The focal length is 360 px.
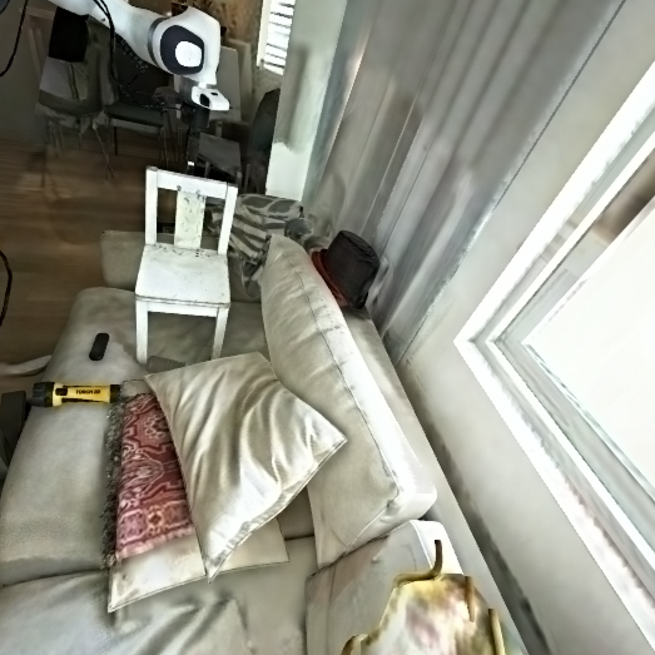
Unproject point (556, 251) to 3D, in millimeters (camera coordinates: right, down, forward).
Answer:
(406, -137, 726)

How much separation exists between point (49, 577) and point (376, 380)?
847mm

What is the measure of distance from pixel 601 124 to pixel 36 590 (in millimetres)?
1305

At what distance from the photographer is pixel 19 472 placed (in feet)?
2.422

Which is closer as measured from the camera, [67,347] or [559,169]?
[559,169]

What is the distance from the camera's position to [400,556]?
0.640m

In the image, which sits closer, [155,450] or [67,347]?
[155,450]

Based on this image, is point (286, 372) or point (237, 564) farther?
point (286, 372)

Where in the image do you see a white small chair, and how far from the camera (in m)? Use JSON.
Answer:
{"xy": [173, 267], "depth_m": 1.076}

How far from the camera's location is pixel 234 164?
7.197ft

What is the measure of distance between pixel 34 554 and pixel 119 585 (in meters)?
0.203

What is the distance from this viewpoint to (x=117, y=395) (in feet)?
2.991

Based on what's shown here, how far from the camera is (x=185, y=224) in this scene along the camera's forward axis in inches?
44.01

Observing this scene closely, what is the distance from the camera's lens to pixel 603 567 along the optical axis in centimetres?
56.0

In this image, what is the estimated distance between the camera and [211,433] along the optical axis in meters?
0.768

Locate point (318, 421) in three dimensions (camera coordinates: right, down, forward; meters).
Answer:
(-0.031, 0.198, 0.742)

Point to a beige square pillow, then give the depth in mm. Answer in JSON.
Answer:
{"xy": [229, 436], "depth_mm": 755}

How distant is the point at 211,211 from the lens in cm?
139.9

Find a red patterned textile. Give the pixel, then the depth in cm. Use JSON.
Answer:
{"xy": [143, 507], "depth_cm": 68.1}

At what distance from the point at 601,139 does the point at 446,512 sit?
0.674 metres

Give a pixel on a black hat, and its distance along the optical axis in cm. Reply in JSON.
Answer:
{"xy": [358, 266], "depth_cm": 106.5}
